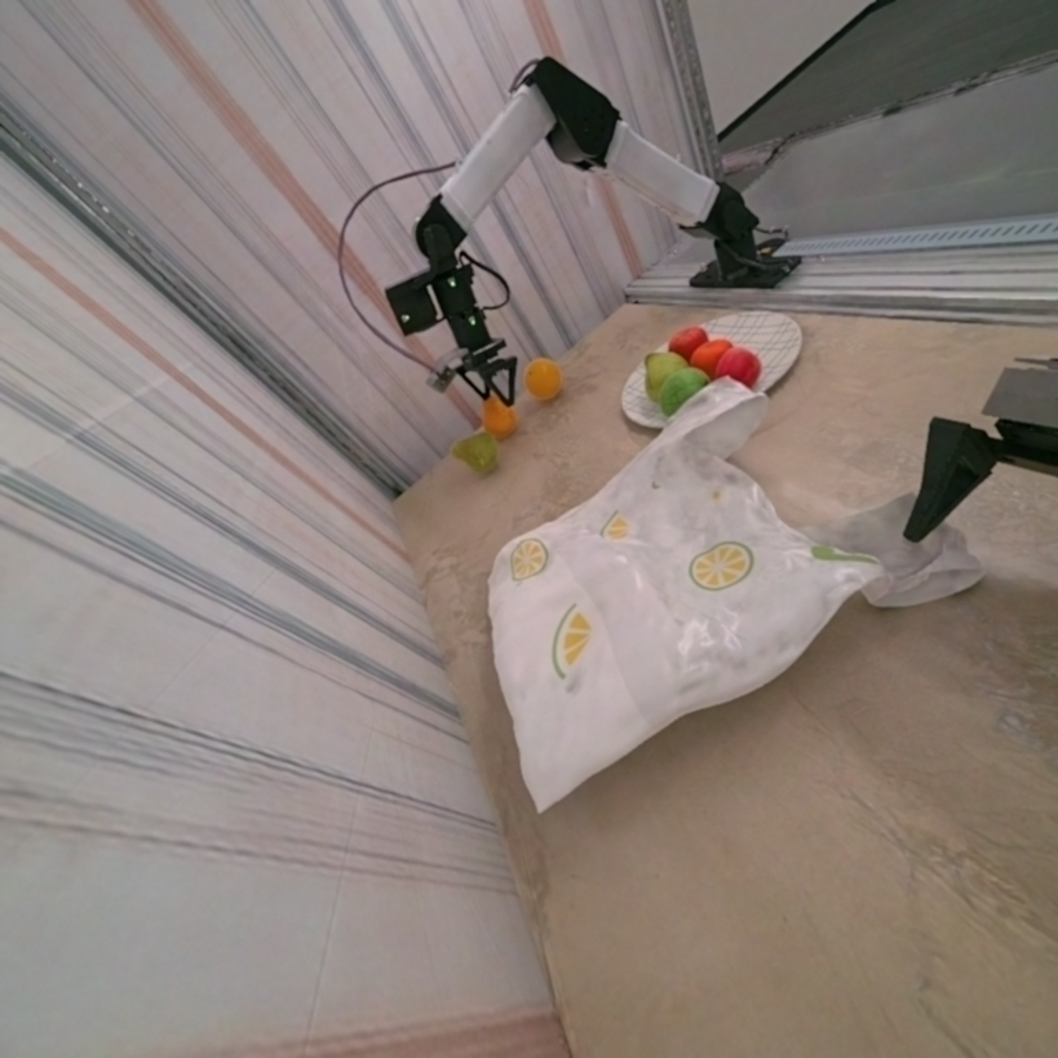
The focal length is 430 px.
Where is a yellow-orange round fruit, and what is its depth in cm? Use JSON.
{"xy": [547, 372], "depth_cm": 81.8}
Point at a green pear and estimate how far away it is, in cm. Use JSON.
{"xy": [469, 449], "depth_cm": 77.4}
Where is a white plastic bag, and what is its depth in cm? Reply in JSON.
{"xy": [682, 537], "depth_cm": 44.0}
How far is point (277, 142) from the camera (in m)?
0.691
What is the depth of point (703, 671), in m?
0.307
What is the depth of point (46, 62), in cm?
57.4
